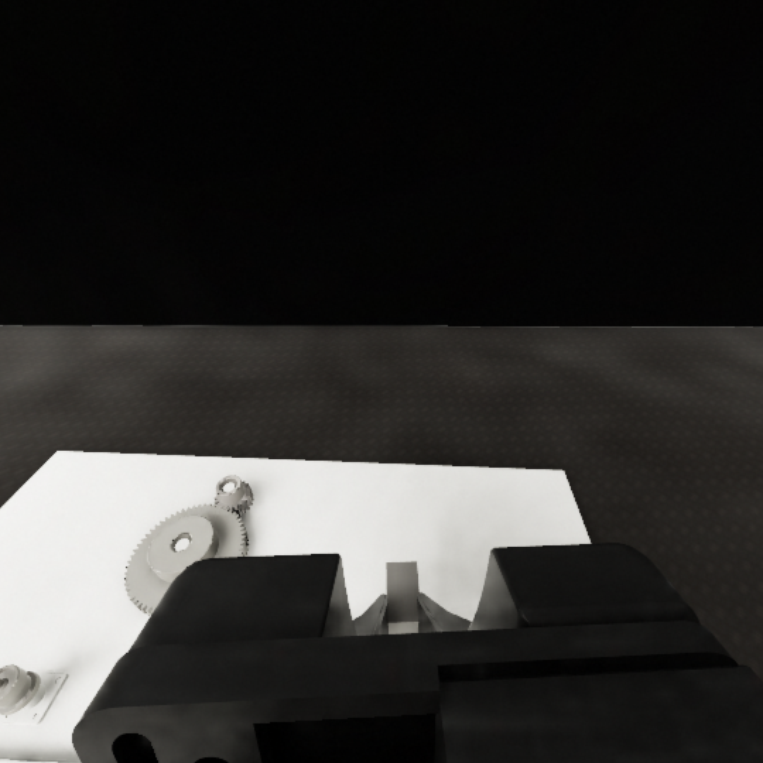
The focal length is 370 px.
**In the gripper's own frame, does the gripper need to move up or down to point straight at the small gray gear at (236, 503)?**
Down.

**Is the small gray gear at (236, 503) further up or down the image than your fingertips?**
Up.

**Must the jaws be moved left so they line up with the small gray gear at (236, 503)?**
Yes.

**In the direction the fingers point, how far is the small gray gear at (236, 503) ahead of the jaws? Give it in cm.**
Around 9.6 cm.

